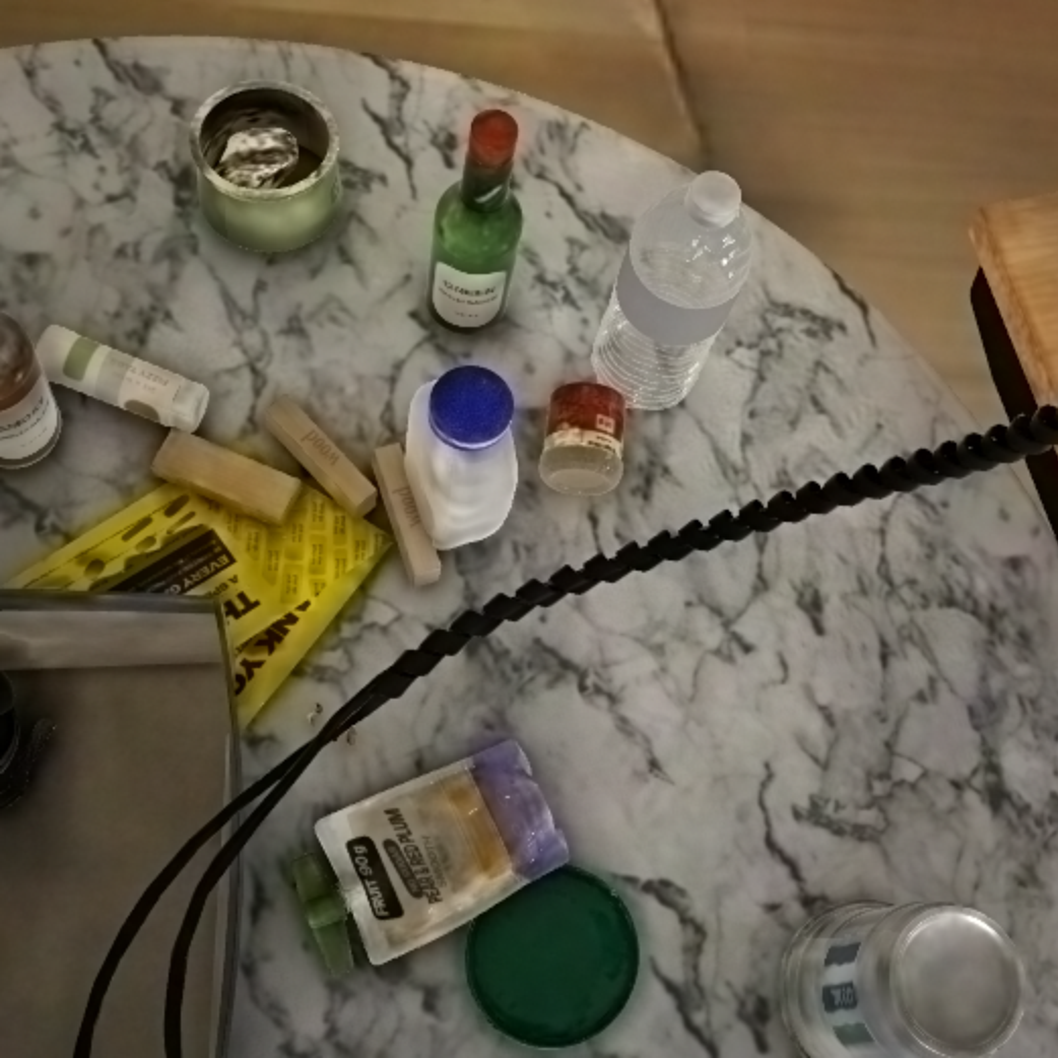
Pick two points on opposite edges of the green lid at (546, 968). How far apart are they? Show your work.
Physical size ≈ 8.7 cm
Edge pixels: (480, 1011), (630, 915)
Apparent size = √((630 − 480)² + (1011 − 915)²) = 178 px
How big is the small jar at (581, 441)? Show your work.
Physical size ≈ 5.9 cm
Edge pixels: (579, 495), (583, 396)
Apparent size = √((583 − 579)² + (495 − 396)²) = 99 px
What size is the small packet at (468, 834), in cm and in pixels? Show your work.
Physical size ≈ 10.9 cm
Edge pixels: (340, 897), (543, 799)
Apparent size = √((543 − 340)² + (897 − 799)²) = 225 px
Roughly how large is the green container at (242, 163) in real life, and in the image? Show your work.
Physical size ≈ 9.8 cm
Edge pixels: (260, 79), (271, 251)
Apparent size = √((271 − 260)² + (251 − 79)²) = 172 px
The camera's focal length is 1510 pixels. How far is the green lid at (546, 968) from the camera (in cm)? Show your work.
Distance = focal length × physical size / apparent size = 1510 × 8.7 / 178 = 73.8 cm
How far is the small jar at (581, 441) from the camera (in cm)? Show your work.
Distance = focal length × physical size / apparent size = 1510 × 5.9 / 99 = 90.0 cm
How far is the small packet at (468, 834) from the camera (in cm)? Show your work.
Distance = focal length × physical size / apparent size = 1510 × 10.9 / 225 = 73.2 cm
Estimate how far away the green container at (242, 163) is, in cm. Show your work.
Distance = focal length × physical size / apparent size = 1510 × 9.8 / 172 = 86.0 cm
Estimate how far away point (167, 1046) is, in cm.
36.7
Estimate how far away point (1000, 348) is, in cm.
100.7
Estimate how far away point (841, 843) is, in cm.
81.2
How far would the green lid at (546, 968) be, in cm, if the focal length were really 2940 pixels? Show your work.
Distance = focal length × physical size / apparent size = 2940 × 8.7 / 178 = 143.7 cm
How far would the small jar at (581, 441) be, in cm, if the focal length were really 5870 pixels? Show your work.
Distance = focal length × physical size / apparent size = 5870 × 5.9 / 99 = 349.8 cm
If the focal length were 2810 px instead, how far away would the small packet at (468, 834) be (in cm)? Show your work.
Distance = focal length × physical size / apparent size = 2810 × 10.9 / 225 = 136.1 cm
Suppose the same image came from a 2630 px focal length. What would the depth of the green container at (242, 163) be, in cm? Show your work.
Distance = focal length × physical size / apparent size = 2630 × 9.8 / 172 = 149.8 cm
